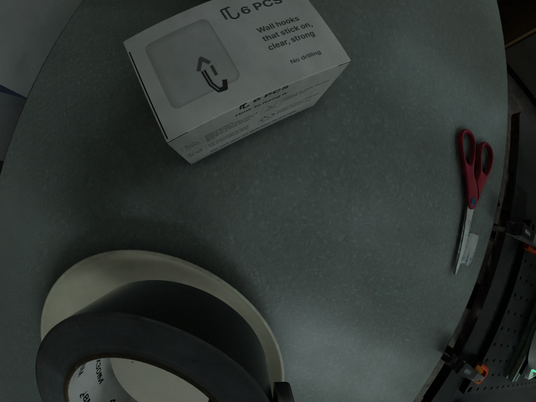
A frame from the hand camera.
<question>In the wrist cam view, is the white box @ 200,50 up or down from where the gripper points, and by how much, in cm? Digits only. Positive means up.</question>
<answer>19.4</answer>
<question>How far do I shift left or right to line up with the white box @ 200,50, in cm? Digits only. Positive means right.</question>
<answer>-3.0</answer>
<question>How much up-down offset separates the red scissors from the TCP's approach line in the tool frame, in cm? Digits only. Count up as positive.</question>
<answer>12.3</answer>
